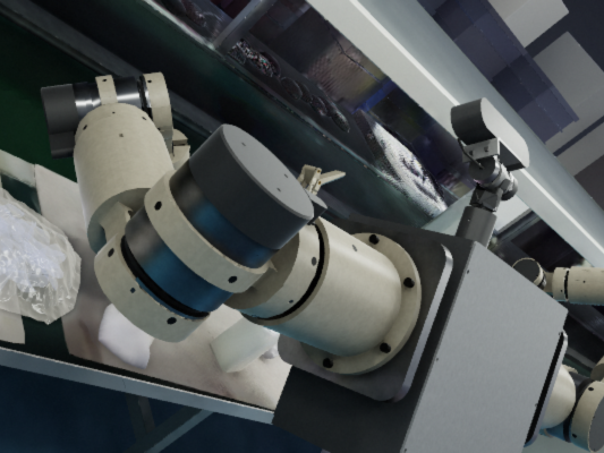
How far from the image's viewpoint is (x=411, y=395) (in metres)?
0.830

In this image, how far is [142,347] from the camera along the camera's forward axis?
3.597 ft

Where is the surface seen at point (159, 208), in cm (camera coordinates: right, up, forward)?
(-11.4, 1.4, 64.2)

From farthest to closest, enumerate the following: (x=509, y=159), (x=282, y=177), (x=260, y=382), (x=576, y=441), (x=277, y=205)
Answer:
(x=260, y=382)
(x=576, y=441)
(x=509, y=159)
(x=282, y=177)
(x=277, y=205)

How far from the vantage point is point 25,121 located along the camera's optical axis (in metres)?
1.311

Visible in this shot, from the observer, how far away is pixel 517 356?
968 mm

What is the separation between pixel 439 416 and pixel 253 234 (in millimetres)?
349

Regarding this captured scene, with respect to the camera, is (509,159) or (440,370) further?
(509,159)

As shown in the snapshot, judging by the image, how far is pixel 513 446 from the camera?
3.308ft

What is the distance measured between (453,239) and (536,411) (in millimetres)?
337

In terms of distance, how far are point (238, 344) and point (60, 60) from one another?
0.689m

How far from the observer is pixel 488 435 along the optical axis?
3.120ft

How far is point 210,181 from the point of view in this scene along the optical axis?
628 mm

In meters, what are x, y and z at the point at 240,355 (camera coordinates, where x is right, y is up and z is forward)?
(-0.095, -0.200, 1.250)

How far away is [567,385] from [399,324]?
0.497 m

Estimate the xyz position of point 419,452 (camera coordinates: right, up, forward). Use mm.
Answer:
(124, -237, 840)

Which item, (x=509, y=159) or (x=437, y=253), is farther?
(x=509, y=159)

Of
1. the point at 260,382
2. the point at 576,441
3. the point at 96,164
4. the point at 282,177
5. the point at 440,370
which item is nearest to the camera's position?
the point at 282,177

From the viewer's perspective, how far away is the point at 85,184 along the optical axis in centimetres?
77.6

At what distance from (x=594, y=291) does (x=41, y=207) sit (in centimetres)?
95.7

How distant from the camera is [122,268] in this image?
655 mm

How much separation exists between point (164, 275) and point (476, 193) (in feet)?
1.648

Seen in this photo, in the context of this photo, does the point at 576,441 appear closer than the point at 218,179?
No
